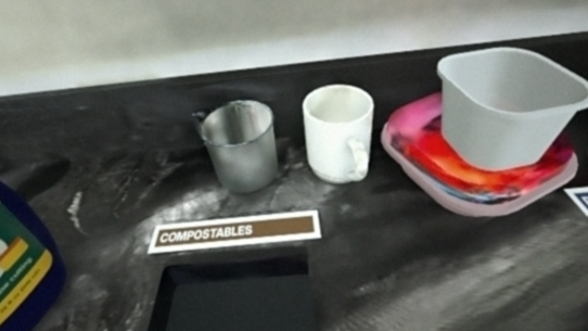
In camera coordinates, the spot at (386, 307) has a depth of thirty-one centimetres.
The distance from the camera to the spot at (154, 126) comes out to forty-five centimetres.
By my estimate, the metal mug at (242, 157) is thirty-seven centimetres from the camera.
Looking through the camera, the light grey tub at (494, 126) is about twenty-nine centimetres away.
The camera depth at the pink plastic container at (473, 209) is thirty-two centimetres.
When the spot at (372, 290) and the spot at (310, 186) are compared by camera distance, the farther is the spot at (310, 186).
The depth of the white cup at (330, 136) is thirty-five centimetres.
Looking through the camera, the spot at (512, 279) is about thirty-two centimetres away.
